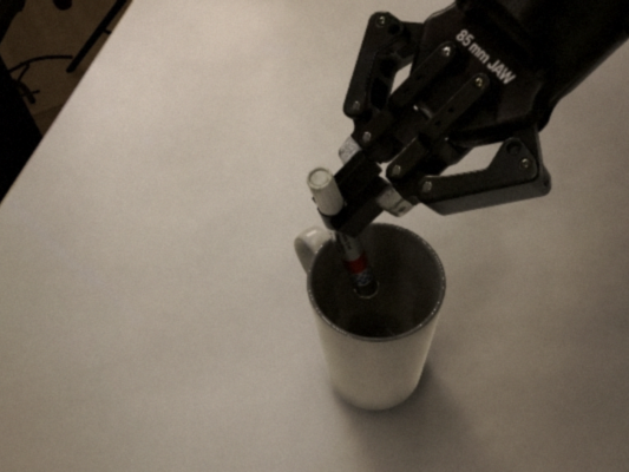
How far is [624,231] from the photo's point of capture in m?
0.611

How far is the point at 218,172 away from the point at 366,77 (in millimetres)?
303

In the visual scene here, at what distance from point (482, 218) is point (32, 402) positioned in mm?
385

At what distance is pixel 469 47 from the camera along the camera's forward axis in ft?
1.198

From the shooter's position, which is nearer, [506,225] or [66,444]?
[66,444]

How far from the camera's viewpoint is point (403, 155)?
368 millimetres

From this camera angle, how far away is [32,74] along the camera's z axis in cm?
179.8

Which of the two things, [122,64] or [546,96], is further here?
[122,64]

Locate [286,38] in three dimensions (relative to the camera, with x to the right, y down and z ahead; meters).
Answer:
(-0.029, -0.203, 0.763)

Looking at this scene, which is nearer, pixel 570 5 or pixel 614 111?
pixel 570 5

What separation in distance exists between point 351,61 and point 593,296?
326 millimetres

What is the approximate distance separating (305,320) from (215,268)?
0.090 meters

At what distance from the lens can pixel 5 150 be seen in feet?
2.931

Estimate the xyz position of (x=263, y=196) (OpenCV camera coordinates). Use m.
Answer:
(-0.044, -0.035, 0.651)

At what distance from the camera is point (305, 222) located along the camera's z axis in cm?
63.3

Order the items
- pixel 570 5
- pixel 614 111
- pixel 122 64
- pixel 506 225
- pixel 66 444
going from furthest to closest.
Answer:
pixel 122 64, pixel 614 111, pixel 506 225, pixel 66 444, pixel 570 5

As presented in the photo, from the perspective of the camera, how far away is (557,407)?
53.2cm

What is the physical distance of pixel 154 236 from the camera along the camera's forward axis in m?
0.634

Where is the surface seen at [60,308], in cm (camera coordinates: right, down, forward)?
(-20.5, 5.9, 59.9)

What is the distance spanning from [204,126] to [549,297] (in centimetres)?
34.6

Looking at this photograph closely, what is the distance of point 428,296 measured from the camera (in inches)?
19.13

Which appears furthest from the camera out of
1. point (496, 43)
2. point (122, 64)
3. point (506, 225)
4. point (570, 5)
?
point (122, 64)

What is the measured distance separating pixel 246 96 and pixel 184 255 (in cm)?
18.6
